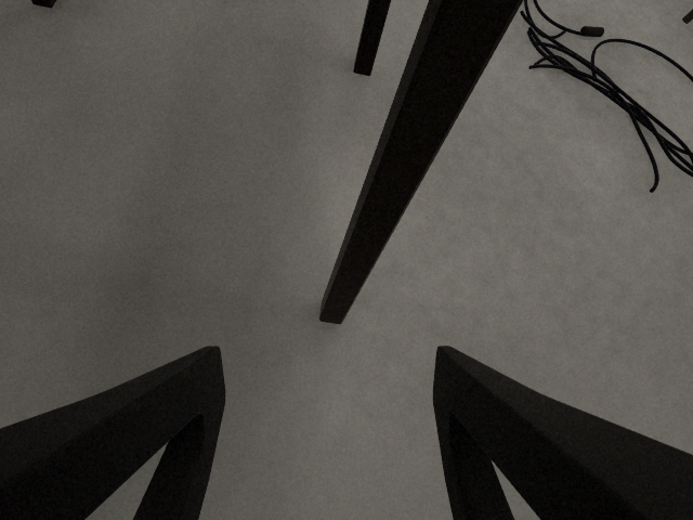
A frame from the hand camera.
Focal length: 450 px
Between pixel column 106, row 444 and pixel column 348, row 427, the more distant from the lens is pixel column 348, row 427.
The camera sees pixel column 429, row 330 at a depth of 28 in.
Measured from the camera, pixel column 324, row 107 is 34 in away.
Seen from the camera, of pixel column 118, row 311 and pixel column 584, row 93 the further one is pixel column 584, row 93.
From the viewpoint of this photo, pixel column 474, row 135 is 35 in away.
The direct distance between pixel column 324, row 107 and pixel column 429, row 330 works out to 18 in.
